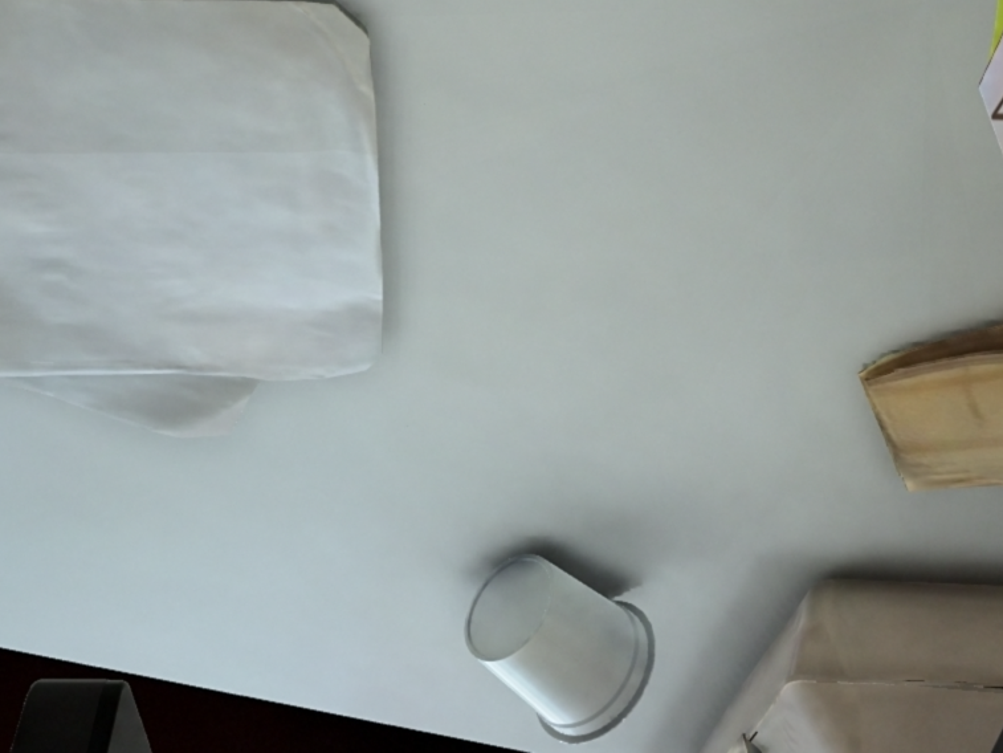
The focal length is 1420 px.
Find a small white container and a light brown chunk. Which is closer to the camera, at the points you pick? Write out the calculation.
Small white container: pixel (580, 680), depth ≈ 44.1 cm
Light brown chunk: pixel (998, 389), depth ≈ 37.4 cm
Depths: 37.4 < 44.1
Closer: light brown chunk
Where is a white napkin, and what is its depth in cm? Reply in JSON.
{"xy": [224, 131], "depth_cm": 30.8}
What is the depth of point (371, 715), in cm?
55.5
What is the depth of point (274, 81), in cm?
29.9
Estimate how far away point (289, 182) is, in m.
0.319
